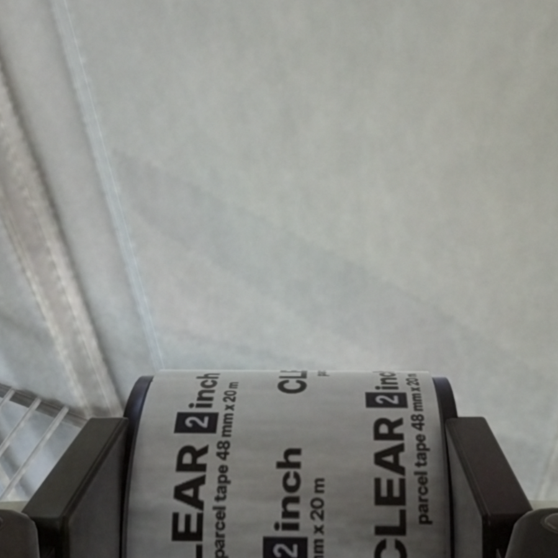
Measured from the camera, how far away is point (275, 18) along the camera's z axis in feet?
0.533

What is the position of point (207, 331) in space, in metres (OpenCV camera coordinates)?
(-0.023, 0.017, 0.257)

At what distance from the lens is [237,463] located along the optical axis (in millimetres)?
129

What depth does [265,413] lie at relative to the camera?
134 millimetres

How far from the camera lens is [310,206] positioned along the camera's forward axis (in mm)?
198

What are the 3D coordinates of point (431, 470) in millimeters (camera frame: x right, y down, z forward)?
(24, 30, 126)

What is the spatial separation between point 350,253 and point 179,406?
8.2 cm

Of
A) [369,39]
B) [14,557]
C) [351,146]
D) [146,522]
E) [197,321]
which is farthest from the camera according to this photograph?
[197,321]

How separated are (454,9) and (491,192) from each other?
4.4 centimetres

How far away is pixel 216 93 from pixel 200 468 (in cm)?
9.2

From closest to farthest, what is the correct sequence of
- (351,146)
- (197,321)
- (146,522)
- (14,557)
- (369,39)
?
(14,557)
(146,522)
(369,39)
(351,146)
(197,321)

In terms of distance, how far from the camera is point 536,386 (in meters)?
0.213

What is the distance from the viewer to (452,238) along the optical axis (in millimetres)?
187

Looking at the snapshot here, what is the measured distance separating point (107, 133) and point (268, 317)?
72 mm

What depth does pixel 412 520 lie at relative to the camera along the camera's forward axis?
124mm

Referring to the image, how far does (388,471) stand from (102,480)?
0.044 metres

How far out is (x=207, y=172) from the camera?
204mm

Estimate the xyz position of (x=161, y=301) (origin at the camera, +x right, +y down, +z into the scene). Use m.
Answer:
(-0.037, 0.007, 0.255)

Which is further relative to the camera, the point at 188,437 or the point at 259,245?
the point at 259,245

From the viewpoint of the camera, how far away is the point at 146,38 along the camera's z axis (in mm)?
180

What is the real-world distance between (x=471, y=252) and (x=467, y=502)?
8.9 cm

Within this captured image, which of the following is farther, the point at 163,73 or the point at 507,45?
the point at 163,73
